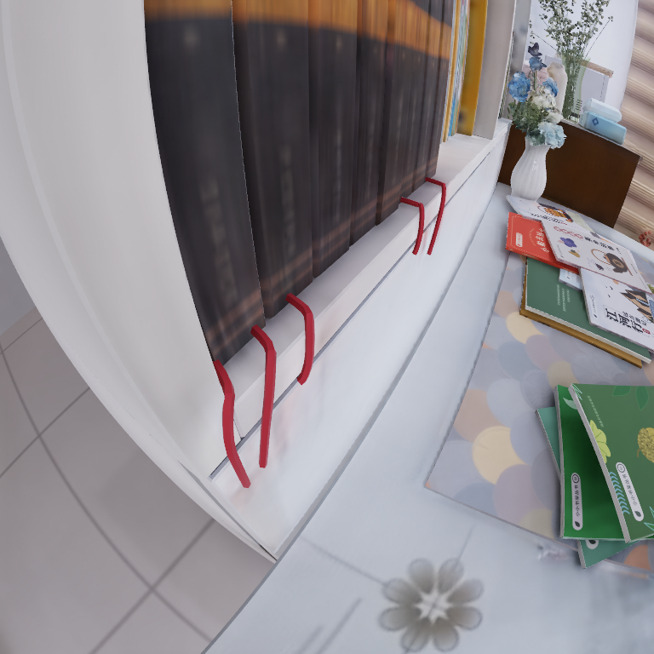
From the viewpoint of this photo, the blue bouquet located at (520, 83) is forty-five centimetres away.
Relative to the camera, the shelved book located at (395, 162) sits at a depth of fourteen centimetres.
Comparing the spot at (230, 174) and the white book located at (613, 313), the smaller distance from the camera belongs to the spot at (230, 174).
